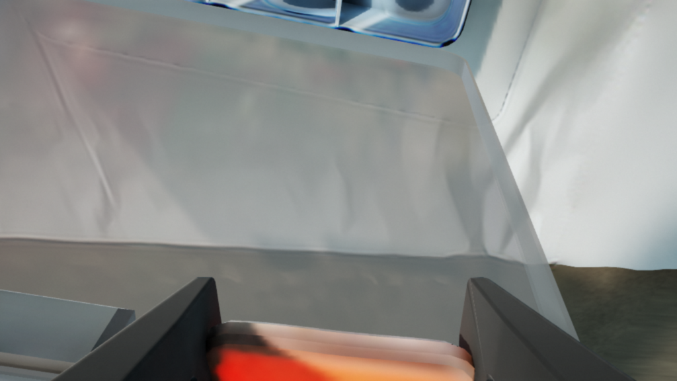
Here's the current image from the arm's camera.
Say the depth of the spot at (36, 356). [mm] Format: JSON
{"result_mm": 86}
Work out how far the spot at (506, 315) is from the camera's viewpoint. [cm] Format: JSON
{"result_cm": 6.4}
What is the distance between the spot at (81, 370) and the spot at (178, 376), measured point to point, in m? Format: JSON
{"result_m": 0.015}
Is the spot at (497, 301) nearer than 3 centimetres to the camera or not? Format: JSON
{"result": false}
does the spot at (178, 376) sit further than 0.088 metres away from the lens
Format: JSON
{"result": false}
